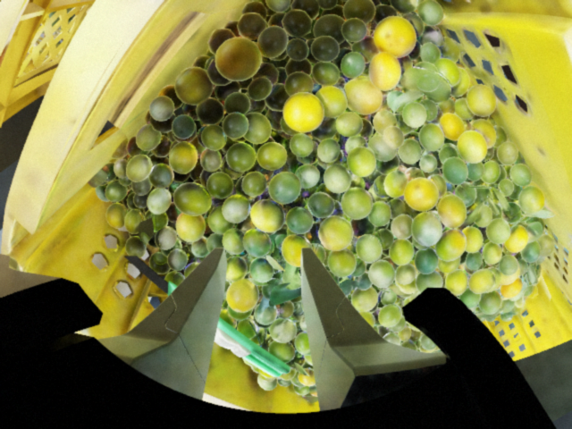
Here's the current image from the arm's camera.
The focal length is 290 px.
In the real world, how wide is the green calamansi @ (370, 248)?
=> Best guess: 1.9 cm.
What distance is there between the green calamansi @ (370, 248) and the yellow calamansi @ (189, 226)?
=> That's roughly 13.7 cm.
